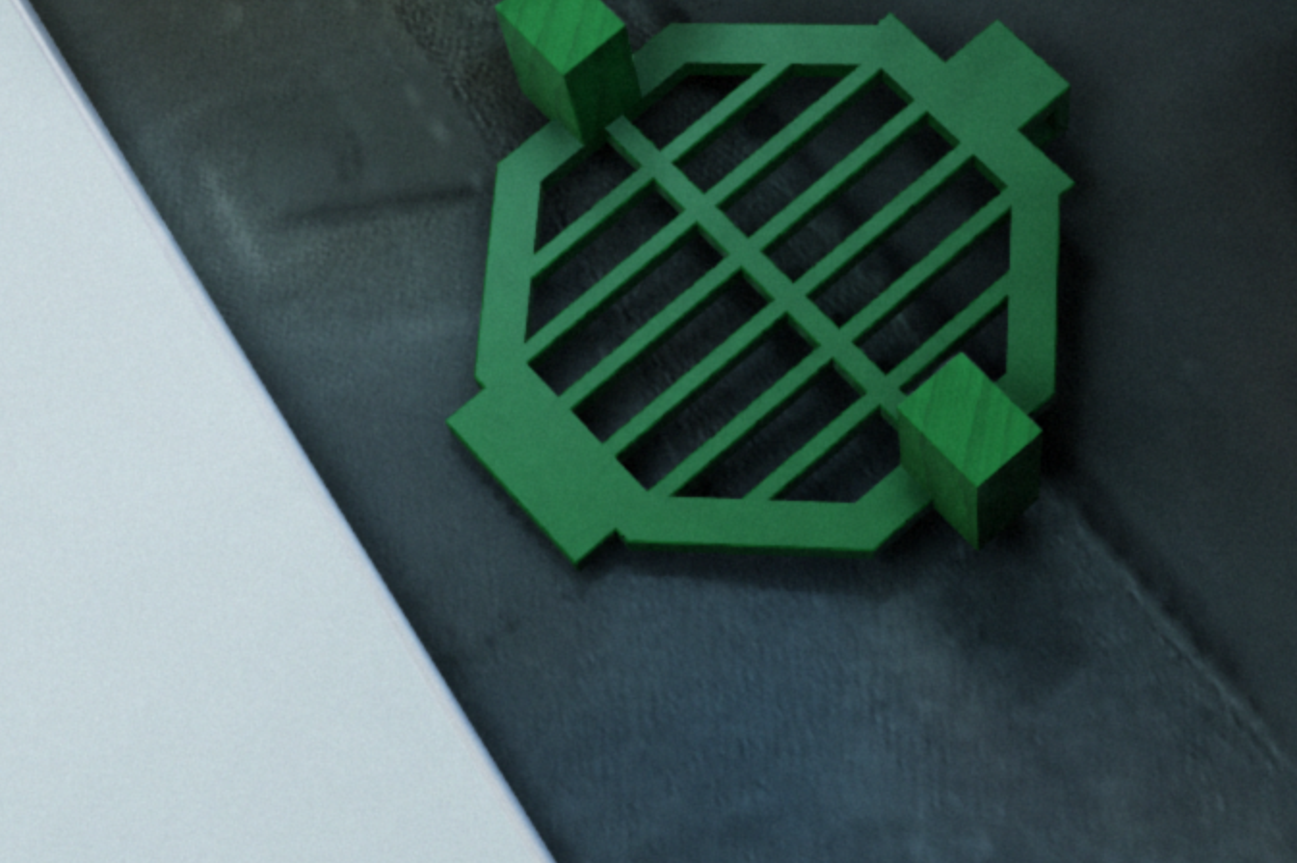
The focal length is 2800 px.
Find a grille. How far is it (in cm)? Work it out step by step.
Pixel: (555, 49)
Opposite edges: (488, 255), (1057, 324)
Apparent span = sqrt((1057 - 488)^2 + (324 - 255)^2) = 573 px
Actual span ≈ 8.4 cm
Distance = focal length * actual span / apparent span = 2800 * 8.4 / 573 = 41.0 cm
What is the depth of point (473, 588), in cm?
40.0
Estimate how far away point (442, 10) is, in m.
0.44
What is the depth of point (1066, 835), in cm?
38.0
